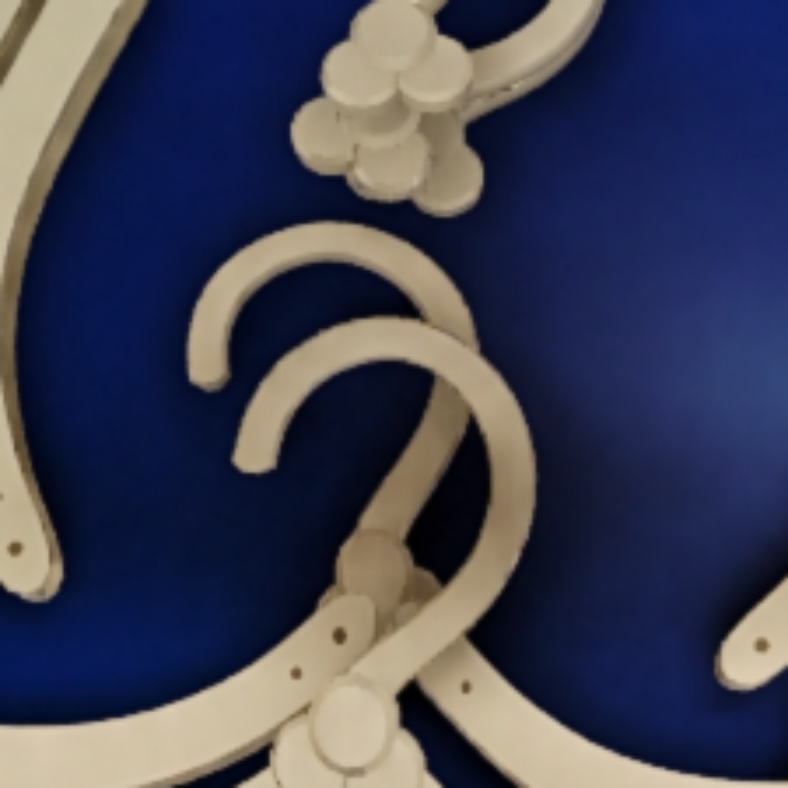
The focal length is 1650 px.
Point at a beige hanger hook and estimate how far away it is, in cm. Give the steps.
Pixel: (376, 47)
Edges: (326, 59), (468, 59)
Span in the image = 468 - 326 = 142 px
Real span ~ 2.2 cm
Distance = focal length * real span / span in the image = 1650 * 2.2 / 142 = 25.6 cm
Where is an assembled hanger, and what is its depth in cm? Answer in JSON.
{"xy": [355, 740], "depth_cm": 24.4}
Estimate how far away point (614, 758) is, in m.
0.248
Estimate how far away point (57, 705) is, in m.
0.259
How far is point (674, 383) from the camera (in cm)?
27.2
